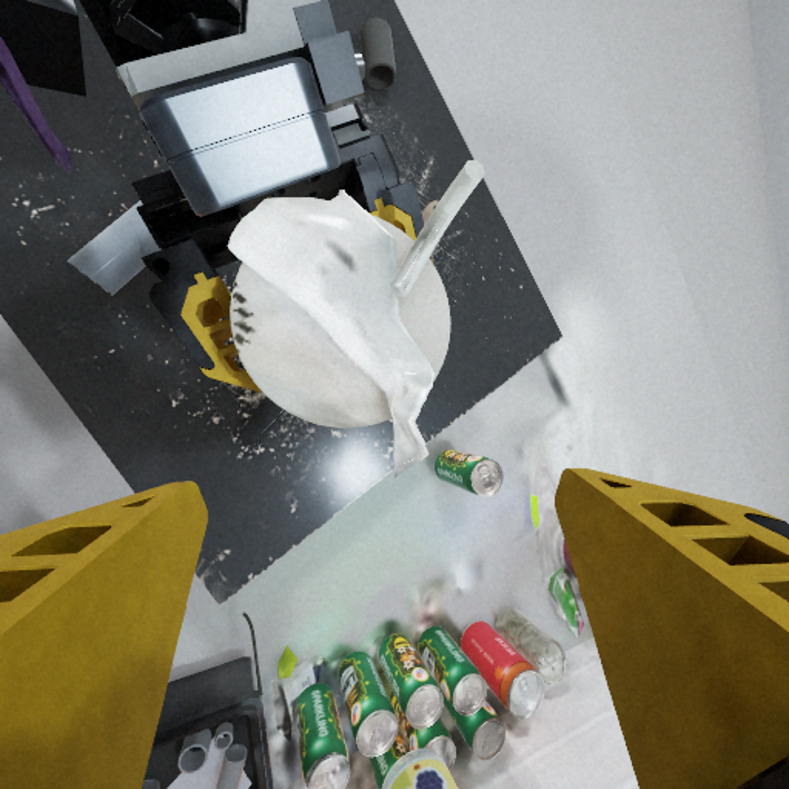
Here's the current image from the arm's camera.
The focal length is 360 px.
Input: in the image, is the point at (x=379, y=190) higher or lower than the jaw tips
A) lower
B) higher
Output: B) higher
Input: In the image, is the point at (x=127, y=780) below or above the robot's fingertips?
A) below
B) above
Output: A) below
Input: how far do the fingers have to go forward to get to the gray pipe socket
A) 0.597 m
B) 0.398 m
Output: B) 0.398 m
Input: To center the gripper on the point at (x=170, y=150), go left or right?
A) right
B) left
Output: B) left
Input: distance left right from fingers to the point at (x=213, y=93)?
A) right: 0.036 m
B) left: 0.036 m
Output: B) left: 0.036 m
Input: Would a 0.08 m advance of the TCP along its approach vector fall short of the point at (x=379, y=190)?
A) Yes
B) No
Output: A) Yes
